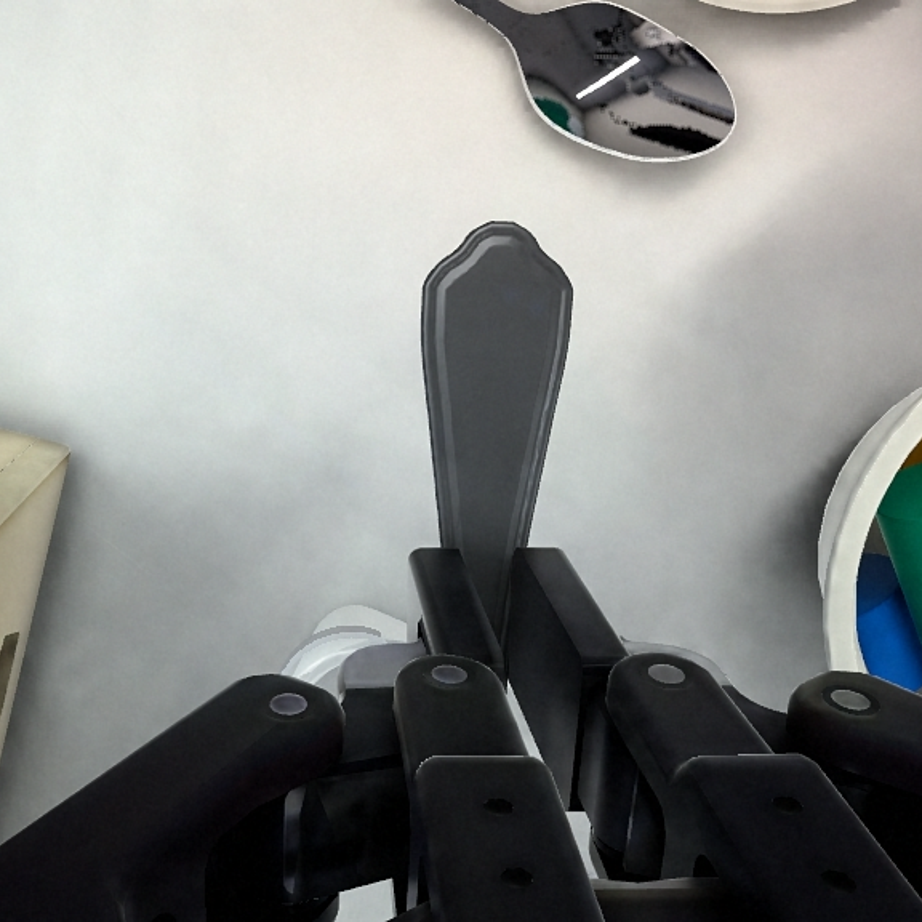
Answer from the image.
Which way and how far, on each of its three axes, should the hand travel to reach the silver spoon? 2.8 inches to the right, 3.0 inches up, 7.1 inches forward
